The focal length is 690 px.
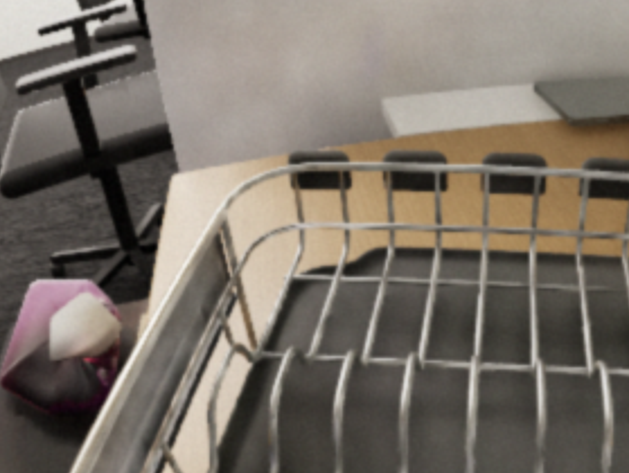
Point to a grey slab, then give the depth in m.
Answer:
(621, 106), 0.712 m

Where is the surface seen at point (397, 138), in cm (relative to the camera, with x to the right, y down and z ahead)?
(8.5, -10.3, 71.8)

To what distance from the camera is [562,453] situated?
1.034 feet

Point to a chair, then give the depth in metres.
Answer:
[120, 134], 1.486 metres

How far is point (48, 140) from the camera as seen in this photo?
153.7 cm

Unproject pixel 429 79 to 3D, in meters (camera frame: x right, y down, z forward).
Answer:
(0.133, -0.191, 0.814)

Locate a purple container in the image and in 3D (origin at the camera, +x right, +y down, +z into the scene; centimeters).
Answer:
[50, 334], at (-30.7, 10.3, 75.7)

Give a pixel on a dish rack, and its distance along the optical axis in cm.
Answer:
(386, 433), 34.5 cm

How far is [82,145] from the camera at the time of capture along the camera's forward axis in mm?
1426

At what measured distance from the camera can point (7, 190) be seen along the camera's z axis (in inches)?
56.02

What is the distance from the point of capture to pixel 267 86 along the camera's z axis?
802 mm

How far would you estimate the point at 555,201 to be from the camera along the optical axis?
57.9cm

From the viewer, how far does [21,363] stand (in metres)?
0.73

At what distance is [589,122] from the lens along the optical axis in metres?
0.69
